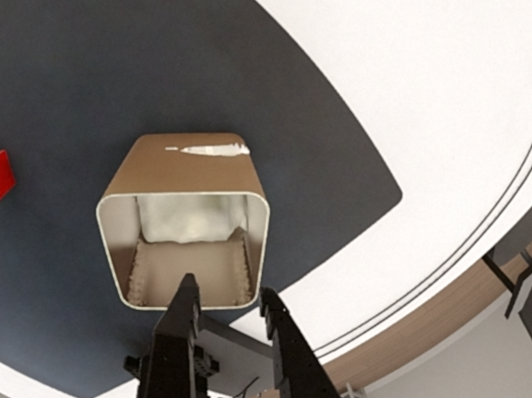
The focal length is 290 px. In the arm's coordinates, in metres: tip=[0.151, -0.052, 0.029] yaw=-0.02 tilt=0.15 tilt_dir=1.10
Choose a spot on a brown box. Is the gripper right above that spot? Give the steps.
Brown box: pixel (141, 169)
Where the gripper would land: (216, 175)
Error right in the picture ≈ -0.037 m
Error up in the picture ≈ 0.030 m
Picture right, in the arm's axes = (cos(yaw), sin(yaw)) = (cos(-0.02), sin(-0.02)) = (1.000, -0.020)
Picture up, in the arm's axes = (-sin(yaw), cos(yaw)) = (0.020, 1.000)
Move = error right × picture right + error up × picture up = -0.037 × (1.000, -0.020) + 0.030 × (0.020, 1.000) = (-0.036, 0.031) m
New position = tip + move = (0.151, -0.052) + (-0.036, 0.031) = (0.115, -0.021) m
Distance to move = √((-0.036)² + 0.031²) = 0.048 m
Lined up (within 0.02 m)? 0.048 ≥ 0.02, so no
